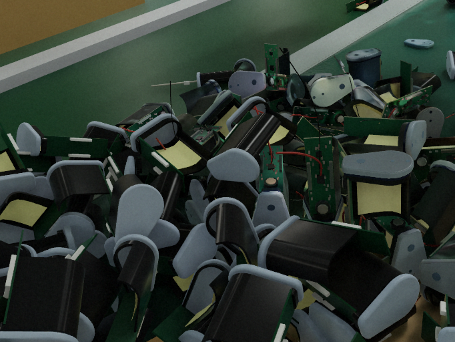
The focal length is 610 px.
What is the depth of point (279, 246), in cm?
29.1
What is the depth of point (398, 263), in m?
0.332
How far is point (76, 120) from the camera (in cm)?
66.6
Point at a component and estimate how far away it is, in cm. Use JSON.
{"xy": [377, 173], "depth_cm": 30.3}
